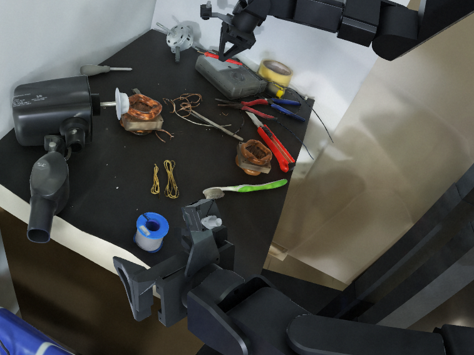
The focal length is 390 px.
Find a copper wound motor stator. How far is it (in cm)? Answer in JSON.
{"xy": [255, 152], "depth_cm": 79.9}
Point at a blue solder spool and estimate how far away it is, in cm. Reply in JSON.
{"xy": [149, 240], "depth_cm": 58.2}
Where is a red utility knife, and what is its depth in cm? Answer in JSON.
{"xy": [285, 157], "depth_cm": 83.3}
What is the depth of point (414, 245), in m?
0.66
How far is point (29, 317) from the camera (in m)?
1.14
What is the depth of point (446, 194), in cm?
59.4
